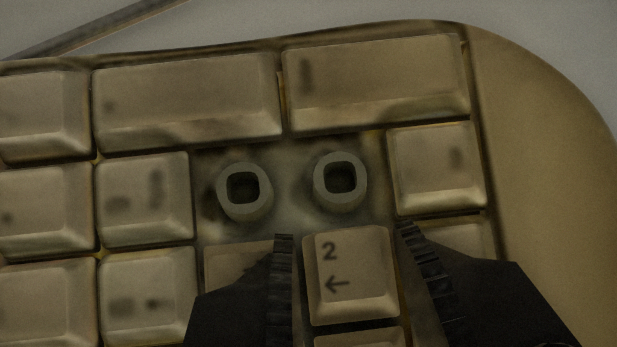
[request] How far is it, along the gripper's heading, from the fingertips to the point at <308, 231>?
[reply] 0.9 cm
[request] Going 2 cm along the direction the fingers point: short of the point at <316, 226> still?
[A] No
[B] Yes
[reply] A
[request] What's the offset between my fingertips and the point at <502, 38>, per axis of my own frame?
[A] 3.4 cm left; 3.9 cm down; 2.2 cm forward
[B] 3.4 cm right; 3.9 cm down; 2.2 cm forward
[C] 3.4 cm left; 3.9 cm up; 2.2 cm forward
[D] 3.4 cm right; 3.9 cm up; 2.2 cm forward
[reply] D
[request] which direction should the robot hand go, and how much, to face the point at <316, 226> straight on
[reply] 0.5 cm left; 0.2 cm up
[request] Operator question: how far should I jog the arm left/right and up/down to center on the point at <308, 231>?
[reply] 0.7 cm left; 0.1 cm up
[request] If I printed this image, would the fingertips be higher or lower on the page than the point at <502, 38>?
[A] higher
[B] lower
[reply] B
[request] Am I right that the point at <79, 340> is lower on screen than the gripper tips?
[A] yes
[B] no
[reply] A
